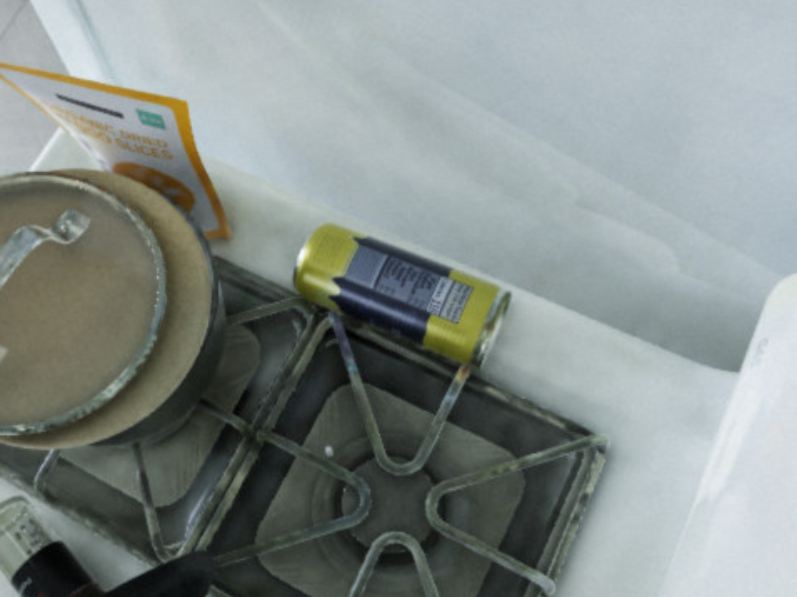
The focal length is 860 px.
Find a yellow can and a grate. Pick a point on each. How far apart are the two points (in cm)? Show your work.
Yellow can: at (322, 274), depth ≈ 59.1 cm
Grate: at (54, 501), depth ≈ 60.3 cm
Gap across the image ≈ 24.5 cm
Depth gap = 60.3 - 59.1 = 1.2 cm
Distance = √(gap across the image² + depth gap²) = √(24.5² + 1.2²) = 24.5 cm
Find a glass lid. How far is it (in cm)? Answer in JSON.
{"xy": [39, 265], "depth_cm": 50.9}
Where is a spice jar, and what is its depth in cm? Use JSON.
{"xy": [47, 587], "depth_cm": 54.8}
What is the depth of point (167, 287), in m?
0.521
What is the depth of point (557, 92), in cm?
51.3
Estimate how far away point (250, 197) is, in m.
0.667
